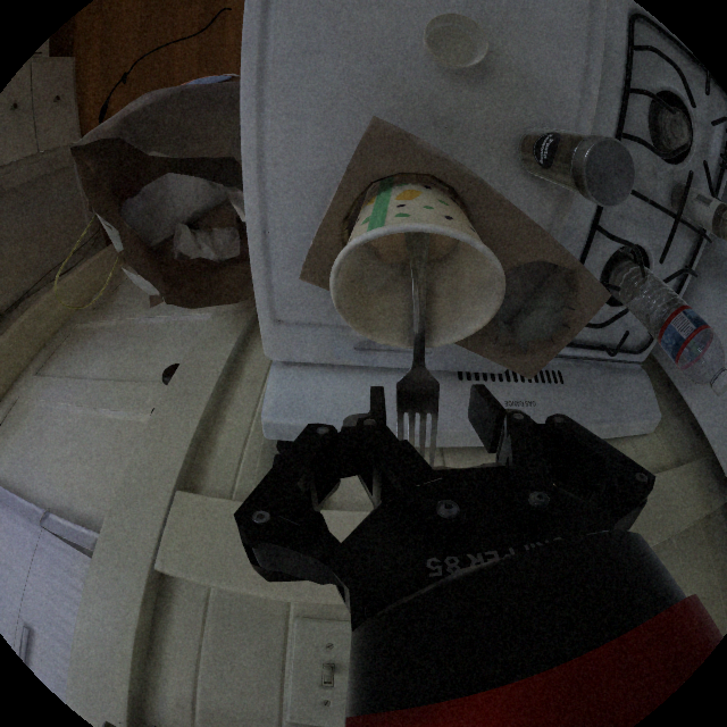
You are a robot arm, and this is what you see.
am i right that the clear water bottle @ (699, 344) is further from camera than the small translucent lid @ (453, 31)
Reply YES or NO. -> YES
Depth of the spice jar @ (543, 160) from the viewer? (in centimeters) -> 15.4
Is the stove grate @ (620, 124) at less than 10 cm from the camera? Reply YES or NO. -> NO
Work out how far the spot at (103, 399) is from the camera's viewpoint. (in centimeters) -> 55.3
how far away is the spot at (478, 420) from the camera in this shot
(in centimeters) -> 15.2
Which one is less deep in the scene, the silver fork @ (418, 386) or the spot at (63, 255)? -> silver fork @ (418, 386)
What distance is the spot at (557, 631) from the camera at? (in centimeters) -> 2.3
